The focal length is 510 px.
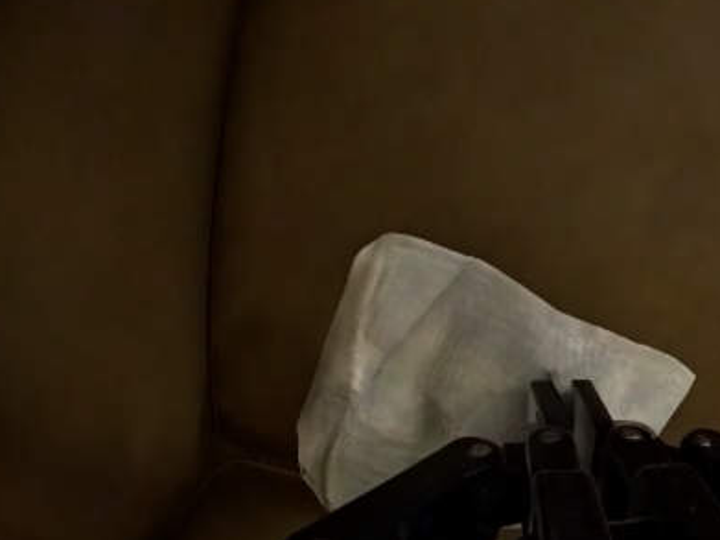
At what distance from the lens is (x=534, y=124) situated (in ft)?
0.76

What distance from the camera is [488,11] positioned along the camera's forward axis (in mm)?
224

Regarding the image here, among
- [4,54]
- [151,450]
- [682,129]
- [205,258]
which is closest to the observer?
[4,54]

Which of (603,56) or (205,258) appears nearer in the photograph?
(603,56)

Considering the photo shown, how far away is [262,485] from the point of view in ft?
1.15

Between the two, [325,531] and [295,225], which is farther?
[295,225]

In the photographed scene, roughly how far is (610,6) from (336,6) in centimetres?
14.2

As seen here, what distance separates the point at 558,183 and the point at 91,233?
22.2 cm

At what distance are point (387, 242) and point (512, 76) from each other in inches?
4.26

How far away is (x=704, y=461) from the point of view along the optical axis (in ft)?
0.30

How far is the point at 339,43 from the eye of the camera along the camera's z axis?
0.831ft

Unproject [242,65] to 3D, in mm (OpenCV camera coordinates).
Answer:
(-74, -122, 285)

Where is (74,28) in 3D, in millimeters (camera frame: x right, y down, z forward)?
(-114, -93, 163)

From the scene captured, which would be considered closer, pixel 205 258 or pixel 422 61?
pixel 422 61

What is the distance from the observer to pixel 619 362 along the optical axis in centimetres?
17.3

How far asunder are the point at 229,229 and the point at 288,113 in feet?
0.27

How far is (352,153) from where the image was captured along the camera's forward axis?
0.26m

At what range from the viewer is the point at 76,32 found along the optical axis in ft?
0.54

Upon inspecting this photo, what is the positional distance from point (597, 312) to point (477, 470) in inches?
6.94

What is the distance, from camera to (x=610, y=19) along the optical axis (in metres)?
0.21

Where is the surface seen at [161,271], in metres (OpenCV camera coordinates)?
(-0.114, 0.000, 0.276)

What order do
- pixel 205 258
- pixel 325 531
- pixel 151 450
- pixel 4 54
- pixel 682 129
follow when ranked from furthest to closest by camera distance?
1. pixel 205 258
2. pixel 151 450
3. pixel 682 129
4. pixel 4 54
5. pixel 325 531

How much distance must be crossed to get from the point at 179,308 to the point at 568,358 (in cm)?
23.4
